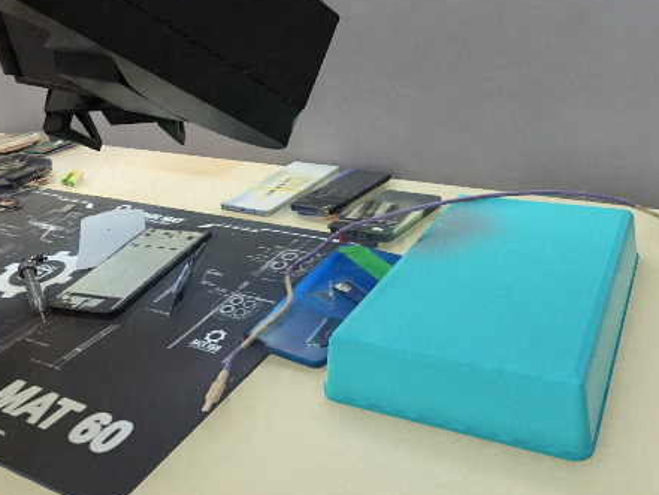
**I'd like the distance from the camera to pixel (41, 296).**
approx. 561 mm

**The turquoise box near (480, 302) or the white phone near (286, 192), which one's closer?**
the turquoise box

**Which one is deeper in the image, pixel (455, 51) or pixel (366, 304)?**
pixel (455, 51)

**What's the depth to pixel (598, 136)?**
approx. 610 mm

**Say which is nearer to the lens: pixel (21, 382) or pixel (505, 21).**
pixel (21, 382)

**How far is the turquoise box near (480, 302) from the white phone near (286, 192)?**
approx. 383 mm

